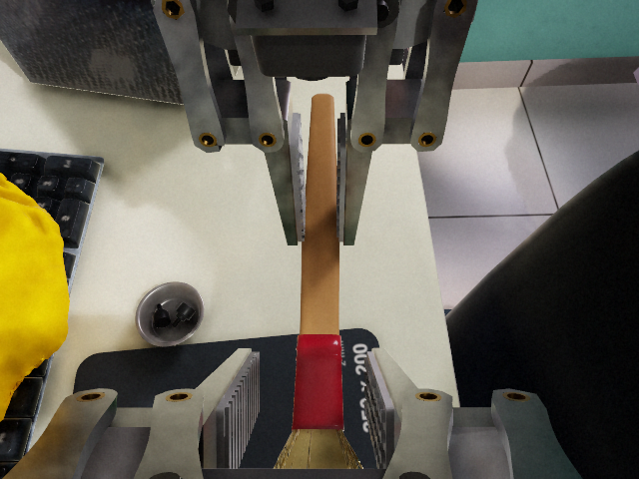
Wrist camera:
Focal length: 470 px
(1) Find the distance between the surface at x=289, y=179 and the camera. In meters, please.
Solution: About 0.177 metres.
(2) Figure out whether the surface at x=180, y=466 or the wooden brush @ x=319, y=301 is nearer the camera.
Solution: The surface at x=180, y=466.
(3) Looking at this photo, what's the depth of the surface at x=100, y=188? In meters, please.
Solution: About 0.373 metres.
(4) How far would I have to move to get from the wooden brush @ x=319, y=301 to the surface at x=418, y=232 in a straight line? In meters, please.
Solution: About 0.179 metres.
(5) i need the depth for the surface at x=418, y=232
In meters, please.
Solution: About 0.351 metres.
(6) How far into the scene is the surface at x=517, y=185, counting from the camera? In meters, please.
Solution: About 1.277 metres.
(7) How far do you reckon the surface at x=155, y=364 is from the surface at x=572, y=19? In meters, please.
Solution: About 1.423 metres.
